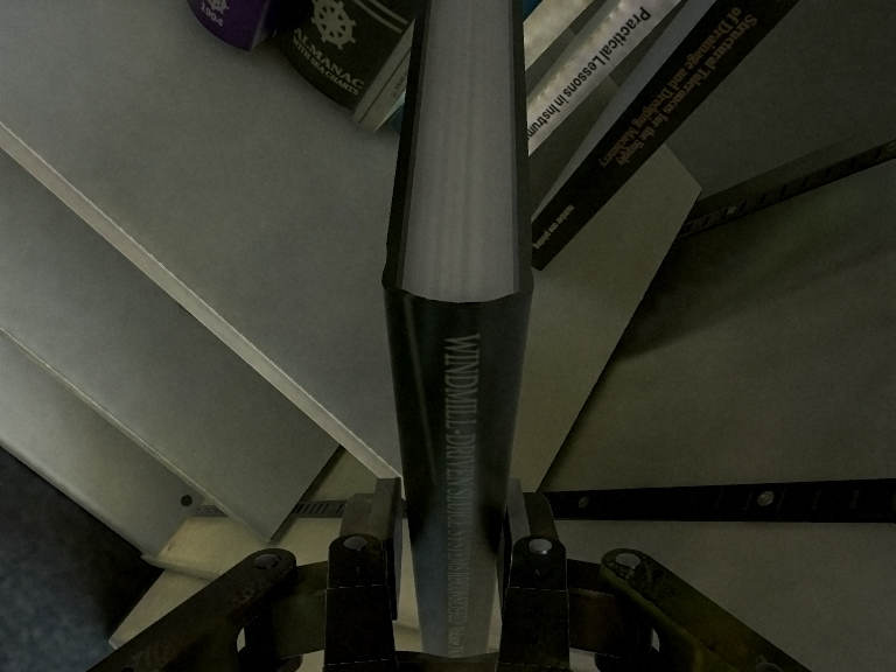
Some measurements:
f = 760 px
Is the white book at <560, 86> within a radius of 430 mm around the gripper fingertips?
Options: Yes | No
Yes
